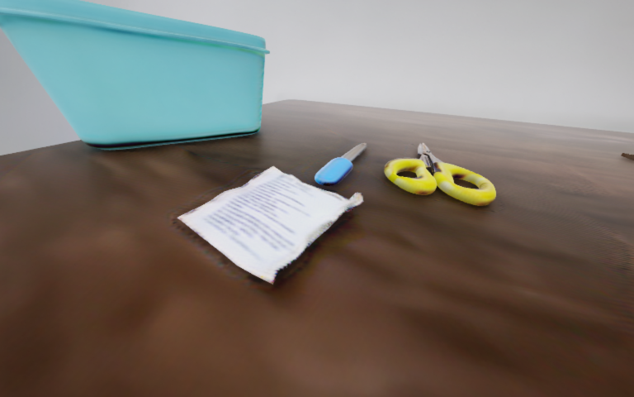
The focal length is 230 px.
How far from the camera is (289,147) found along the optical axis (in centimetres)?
16.4

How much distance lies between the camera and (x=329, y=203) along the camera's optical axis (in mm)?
86

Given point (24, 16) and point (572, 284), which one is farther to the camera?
point (24, 16)

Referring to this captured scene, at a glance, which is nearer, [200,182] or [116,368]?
[116,368]

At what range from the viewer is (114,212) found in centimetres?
7.8

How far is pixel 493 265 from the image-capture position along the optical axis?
0.223 feet

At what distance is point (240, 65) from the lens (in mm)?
151

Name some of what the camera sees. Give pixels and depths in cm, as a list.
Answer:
- white packet (238,227): 6.6 cm
- yellow handled scissors (423,185): 10.5 cm
- turquoise plastic box (144,81): 12.2 cm
- blue handled nail file (330,176): 11.2 cm

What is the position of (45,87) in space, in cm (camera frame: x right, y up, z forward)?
(-13.2, 5.4, 11.0)

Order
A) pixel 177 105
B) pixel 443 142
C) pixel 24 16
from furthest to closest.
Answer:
pixel 443 142 > pixel 177 105 > pixel 24 16

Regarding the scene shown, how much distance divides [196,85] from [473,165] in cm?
18.9

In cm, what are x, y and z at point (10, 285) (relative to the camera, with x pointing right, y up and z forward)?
(-6.9, -2.0, 5.1)

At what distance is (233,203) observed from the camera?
0.079 m

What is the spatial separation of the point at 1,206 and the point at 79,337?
2.96 inches

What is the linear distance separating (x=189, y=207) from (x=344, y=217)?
59 mm

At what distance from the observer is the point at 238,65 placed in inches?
5.89

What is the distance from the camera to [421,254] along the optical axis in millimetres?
70

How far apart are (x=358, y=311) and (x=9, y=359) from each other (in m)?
0.063
